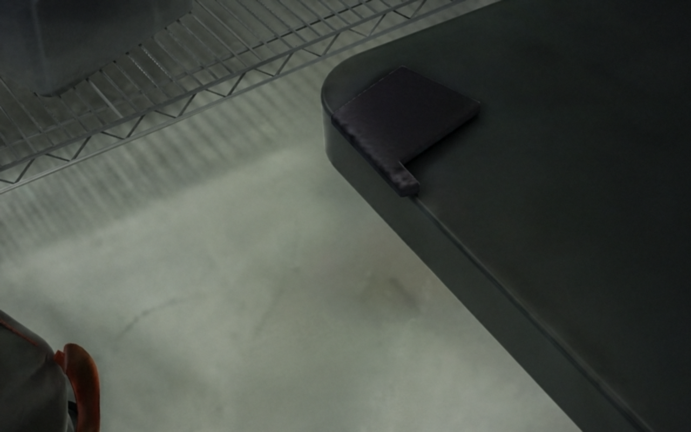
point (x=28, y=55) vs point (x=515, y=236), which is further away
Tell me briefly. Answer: From the camera's viewpoint, the farther of point (x=28, y=55) and point (x=515, y=236) is point (x=28, y=55).
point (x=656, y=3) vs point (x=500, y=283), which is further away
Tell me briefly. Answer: From the camera's viewpoint, the farther of point (x=656, y=3) and point (x=500, y=283) is point (x=656, y=3).
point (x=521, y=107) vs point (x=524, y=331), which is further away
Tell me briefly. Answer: From the camera's viewpoint, the farther of point (x=521, y=107) and point (x=524, y=331) is point (x=521, y=107).
